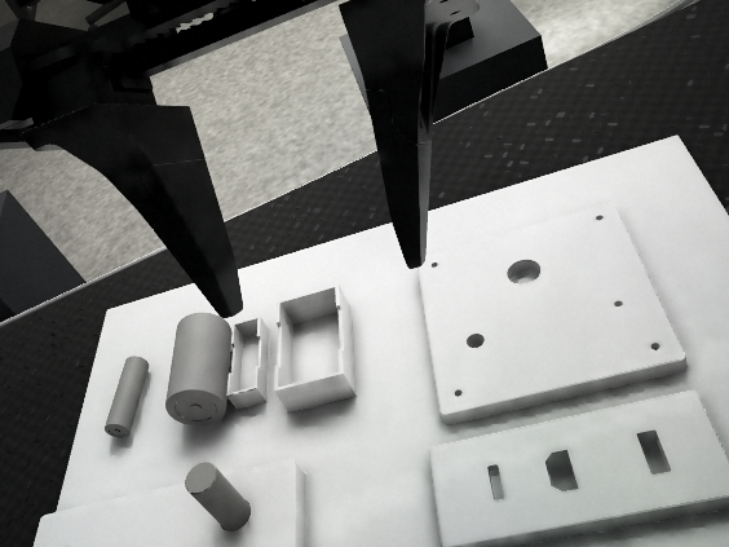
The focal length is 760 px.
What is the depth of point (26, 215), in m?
0.782
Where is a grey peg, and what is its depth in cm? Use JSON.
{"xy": [226, 495], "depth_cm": 34.5}
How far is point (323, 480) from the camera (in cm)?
37.4
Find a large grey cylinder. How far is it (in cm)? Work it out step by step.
Pixel: (194, 366)
Edge pixels: (193, 425), (209, 313)
Span in the image = √((209 - 193)² + (425 - 313)²) = 113 px
Real span ≈ 6.5 cm
Depth = focal length × real span / span in the image = 760 × 6.5 / 113 = 43.7 cm
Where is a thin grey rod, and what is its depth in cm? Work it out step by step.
Pixel: (129, 382)
Edge pixels: (115, 437), (138, 357)
Span in the image = √((138 - 115)² + (437 - 357)²) = 83 px
Real span ≈ 5.1 cm
Depth = focal length × real span / span in the image = 760 × 5.1 / 83 = 46.7 cm
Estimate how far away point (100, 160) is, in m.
0.222
